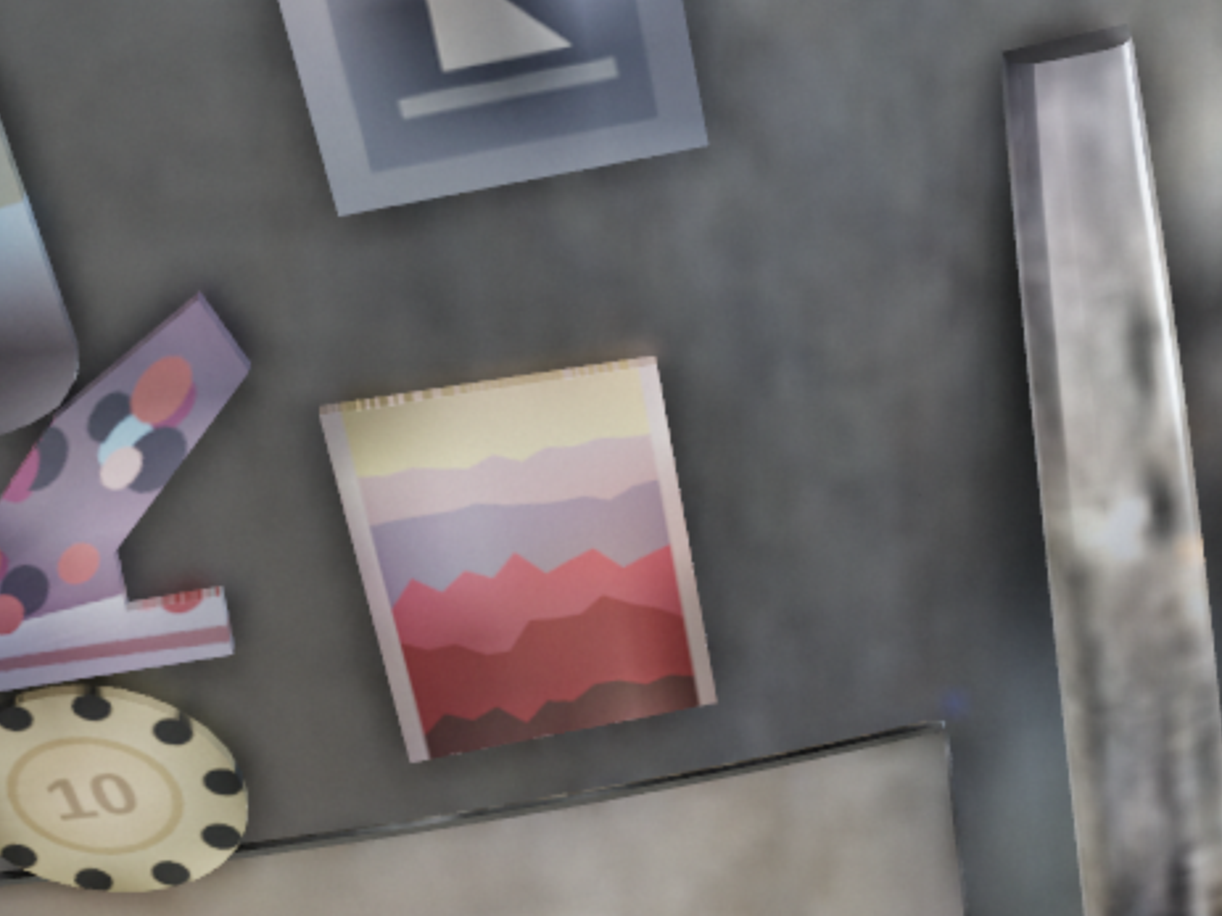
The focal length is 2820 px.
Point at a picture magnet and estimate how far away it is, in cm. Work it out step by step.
Pixel: (579, 587)
Edge pixels: (364, 584), (685, 526)
Apparent size = √((685 - 364)² + (584 - 526)²) = 326 px
Actual size ≈ 6.5 cm
Depth = focal length × actual size / apparent size = 2820 × 6.5 / 326 = 56.2 cm
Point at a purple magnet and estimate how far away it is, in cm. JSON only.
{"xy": [3, 619], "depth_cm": 56.4}
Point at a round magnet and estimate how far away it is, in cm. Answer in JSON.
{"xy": [104, 764], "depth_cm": 59.1}
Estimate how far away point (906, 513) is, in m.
0.58
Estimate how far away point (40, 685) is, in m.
0.58
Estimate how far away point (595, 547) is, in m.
0.57
